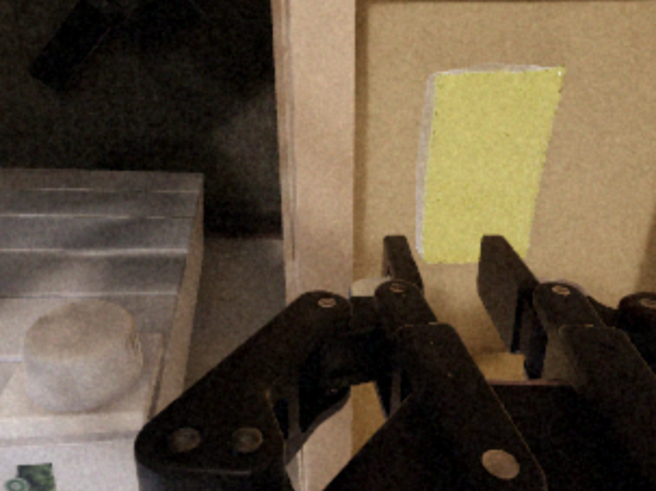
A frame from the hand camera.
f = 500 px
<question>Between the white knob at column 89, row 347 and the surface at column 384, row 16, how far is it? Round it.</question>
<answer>24 cm.</answer>
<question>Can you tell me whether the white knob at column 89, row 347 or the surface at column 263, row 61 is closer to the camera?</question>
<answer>The white knob at column 89, row 347.</answer>
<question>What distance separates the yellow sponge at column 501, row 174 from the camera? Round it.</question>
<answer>29 cm.</answer>
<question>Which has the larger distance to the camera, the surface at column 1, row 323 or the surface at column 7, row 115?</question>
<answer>The surface at column 7, row 115.</answer>
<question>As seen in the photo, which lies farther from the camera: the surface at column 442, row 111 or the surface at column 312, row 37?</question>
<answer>The surface at column 442, row 111.</answer>
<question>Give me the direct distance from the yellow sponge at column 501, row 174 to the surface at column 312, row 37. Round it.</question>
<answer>18 cm.</answer>
